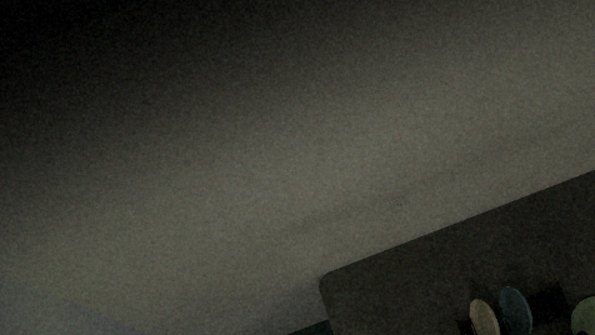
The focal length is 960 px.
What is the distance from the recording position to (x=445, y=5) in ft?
6.886

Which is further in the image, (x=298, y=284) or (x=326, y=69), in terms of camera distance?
(x=298, y=284)

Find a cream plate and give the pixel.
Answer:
[480,313]

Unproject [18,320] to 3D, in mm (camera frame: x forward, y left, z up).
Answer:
(2652, 766, -420)

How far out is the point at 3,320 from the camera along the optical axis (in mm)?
2566

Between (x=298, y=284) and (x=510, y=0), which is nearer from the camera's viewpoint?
(x=510, y=0)

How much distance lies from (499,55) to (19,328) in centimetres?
147.9

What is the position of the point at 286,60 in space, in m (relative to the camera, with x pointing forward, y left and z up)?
(2.100, 0.023, 0.234)

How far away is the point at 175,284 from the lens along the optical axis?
3.242 meters

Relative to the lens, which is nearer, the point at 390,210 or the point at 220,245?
the point at 220,245

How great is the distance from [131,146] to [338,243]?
1.315 m

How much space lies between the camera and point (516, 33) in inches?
91.79

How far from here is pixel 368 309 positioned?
11.809 feet

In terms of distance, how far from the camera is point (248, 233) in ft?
9.885

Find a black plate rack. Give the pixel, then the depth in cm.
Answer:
(540, 308), 344.1 cm

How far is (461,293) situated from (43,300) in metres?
1.525

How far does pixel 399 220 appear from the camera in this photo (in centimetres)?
339.0

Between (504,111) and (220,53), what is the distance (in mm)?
1096

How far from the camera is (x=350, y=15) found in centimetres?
201.2
